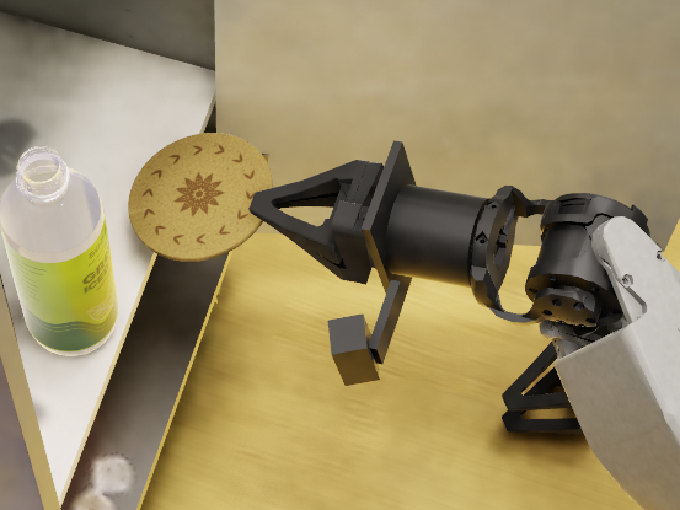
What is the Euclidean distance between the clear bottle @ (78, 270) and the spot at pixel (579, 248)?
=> roughly 1.0 ft
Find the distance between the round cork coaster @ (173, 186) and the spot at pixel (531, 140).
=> roughly 0.9 ft
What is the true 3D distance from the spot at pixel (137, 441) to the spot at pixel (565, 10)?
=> roughly 1.5 ft
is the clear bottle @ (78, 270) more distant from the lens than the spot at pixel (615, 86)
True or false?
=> false
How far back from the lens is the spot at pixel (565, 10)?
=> roughly 3.9 ft
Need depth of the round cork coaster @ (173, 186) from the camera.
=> roughly 4.0 ft
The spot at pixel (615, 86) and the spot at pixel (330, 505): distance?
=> roughly 1.5 ft
